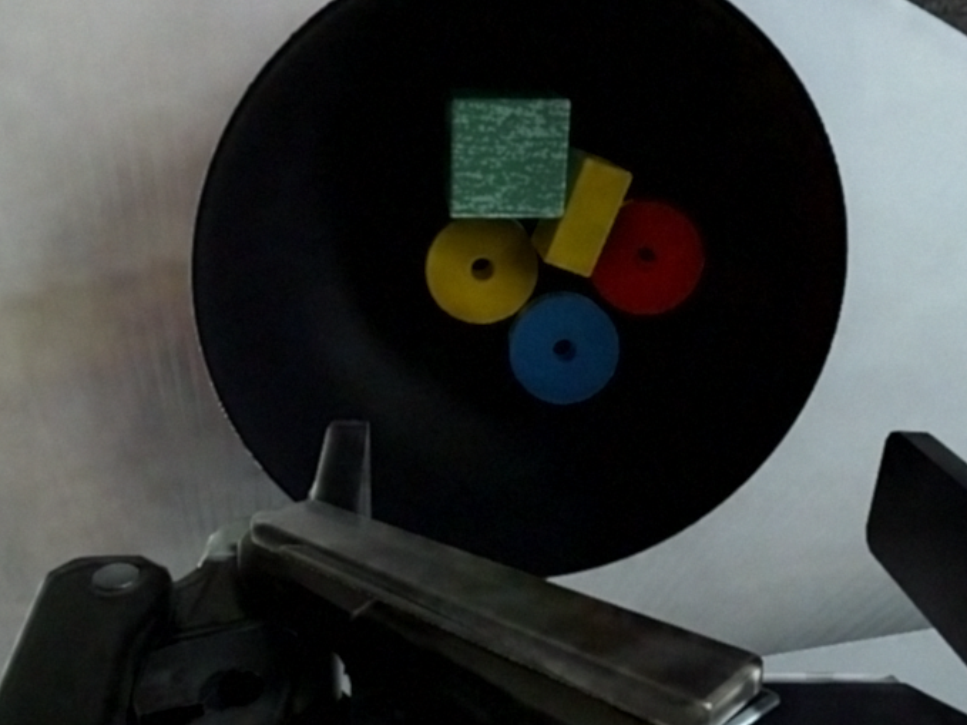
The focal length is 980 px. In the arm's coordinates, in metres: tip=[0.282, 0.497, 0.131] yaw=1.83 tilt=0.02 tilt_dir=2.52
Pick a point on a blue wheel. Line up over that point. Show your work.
Blue wheel: pixel (534, 341)
Spot straight below the gripper: (517, 263)
Error right in the image ≈ 0.008 m
Error up in the image ≈ -0.025 m
Image right, in the arm's axes = (cos(yaw), sin(yaw)) = (cos(1.83), sin(1.83)) = (-0.256, 0.967)
Image up, in the arm's axes = (-sin(yaw), cos(yaw)) = (-0.967, -0.256)
Move = error right × image right + error up × image up = 0.008 × (-0.256, 0.967) + (-0.025) × (-0.967, -0.256) = (0.022, 0.014) m
Goal = tip + move = (0.282, 0.497) + (0.022, 0.014) = (0.304, 0.511) m
Distance to move = √(0.022² + 0.014²) = 0.026 m
Already lined up (within 0.02 m)? 0.026 ≥ 0.02, so no
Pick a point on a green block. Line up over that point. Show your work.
Green block: pixel (520, 134)
Spot straight below the gripper: (517, 263)
Error right in the image ≈ -0.004 m
Error up in the image ≈ 0.041 m
Image right, in the arm's axes = (cos(yaw), sin(yaw)) = (cos(1.83), sin(1.83)) = (-0.256, 0.967)
Image up, in the arm's axes = (-sin(yaw), cos(yaw)) = (-0.967, -0.256)
Move = error right × image right + error up × image up = -0.004 × (-0.256, 0.967) + 0.041 × (-0.967, -0.256) = (-0.039, -0.014) m
Goal = tip + move = (0.282, 0.497) + (-0.039, -0.014) = (0.243, 0.483) m
Distance to move = √((-0.039)² + (-0.014)²) = 0.041 m
Already lined up (within 0.02 m)? 0.041 ≥ 0.02, so no
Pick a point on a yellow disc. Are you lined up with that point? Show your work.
Yellow disc: pixel (445, 277)
Spot straight below the gripper: (517, 263)
Error right in the image ≈ -0.022 m
Error up in the image ≈ -0.005 m
Image right, in the arm's axes = (cos(yaw), sin(yaw)) = (cos(1.83), sin(1.83)) = (-0.256, 0.967)
Image up, in the arm's axes = (-sin(yaw), cos(yaw)) = (-0.967, -0.256)
Move = error right × image right + error up × image up = -0.022 × (-0.256, 0.967) + (-0.005) × (-0.967, -0.256) = (0.010, -0.020) m
Goal = tip + move = (0.282, 0.497) + (0.010, -0.020) = (0.292, 0.477) m
Distance to move = √(0.010² + (-0.020)²) = 0.022 m
Lined up (within 0.02 m)? 0.022 ≥ 0.02, so no
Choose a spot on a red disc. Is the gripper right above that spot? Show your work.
Red disc: pixel (657, 288)
Spot straight below the gripper: (517, 263)
Error right in the image ≈ 0.043 m
Error up in the image ≈ -0.004 m
Image right, in the arm's axes = (cos(yaw), sin(yaw)) = (cos(1.83), sin(1.83)) = (-0.256, 0.967)
Image up, in the arm's axes = (-sin(yaw), cos(yaw)) = (-0.967, -0.256)
Move = error right × image right + error up × image up = 0.043 × (-0.256, 0.967) + (-0.004) × (-0.967, -0.256) = (-0.007, 0.043) m
Goal = tip + move = (0.282, 0.497) + (-0.007, 0.043) = (0.275, 0.540) m
Distance to move = √((-0.007)² + 0.043²) = 0.044 m
Lined up (within 0.02 m)? 0.044 ≥ 0.02, so no
